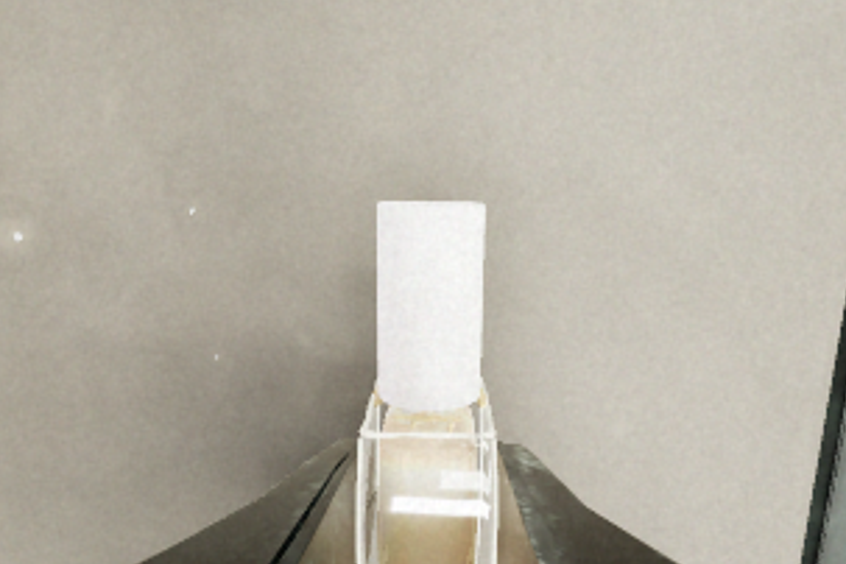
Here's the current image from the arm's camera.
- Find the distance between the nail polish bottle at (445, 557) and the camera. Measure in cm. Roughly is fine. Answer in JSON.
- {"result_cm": 9}
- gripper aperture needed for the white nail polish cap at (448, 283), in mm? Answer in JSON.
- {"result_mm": 15}
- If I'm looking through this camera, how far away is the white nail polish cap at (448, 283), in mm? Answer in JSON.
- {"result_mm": 84}
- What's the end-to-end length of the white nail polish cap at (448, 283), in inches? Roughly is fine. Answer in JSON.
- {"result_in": 1}
